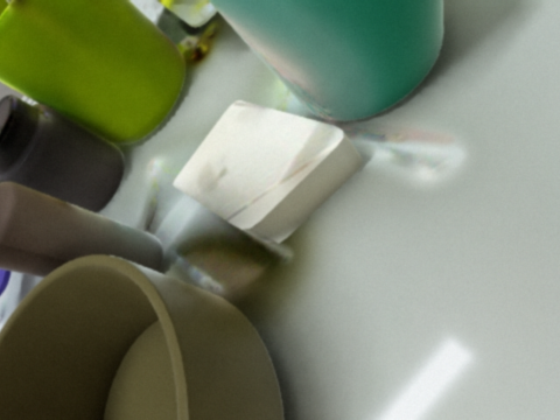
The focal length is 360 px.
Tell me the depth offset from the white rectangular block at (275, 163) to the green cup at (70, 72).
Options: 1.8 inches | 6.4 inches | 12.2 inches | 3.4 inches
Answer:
1.8 inches
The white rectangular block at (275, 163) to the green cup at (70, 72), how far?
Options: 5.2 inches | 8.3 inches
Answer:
5.2 inches
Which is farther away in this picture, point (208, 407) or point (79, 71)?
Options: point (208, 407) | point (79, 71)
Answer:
point (79, 71)
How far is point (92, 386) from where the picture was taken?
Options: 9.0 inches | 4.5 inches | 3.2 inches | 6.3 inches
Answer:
6.3 inches
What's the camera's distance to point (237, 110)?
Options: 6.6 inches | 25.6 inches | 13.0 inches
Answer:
6.6 inches
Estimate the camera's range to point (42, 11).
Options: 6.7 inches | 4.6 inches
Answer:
6.7 inches
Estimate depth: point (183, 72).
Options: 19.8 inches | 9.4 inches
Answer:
9.4 inches
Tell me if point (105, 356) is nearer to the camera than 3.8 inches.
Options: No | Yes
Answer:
No
